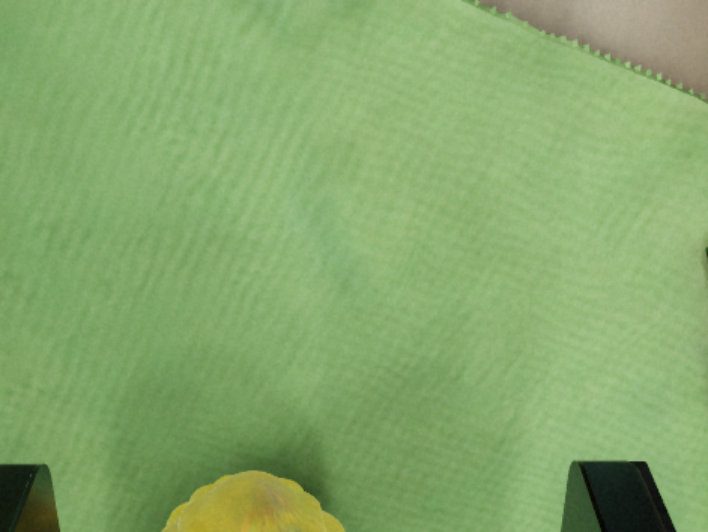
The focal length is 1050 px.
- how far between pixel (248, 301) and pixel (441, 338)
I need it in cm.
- 2.7 centimeters.
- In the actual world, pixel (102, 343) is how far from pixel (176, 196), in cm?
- 2.5 centimeters.
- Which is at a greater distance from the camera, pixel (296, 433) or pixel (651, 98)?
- Pixel (296, 433).
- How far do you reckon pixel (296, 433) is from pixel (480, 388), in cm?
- 2.7 centimeters.
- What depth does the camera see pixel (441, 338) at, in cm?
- 14.7 centimeters.
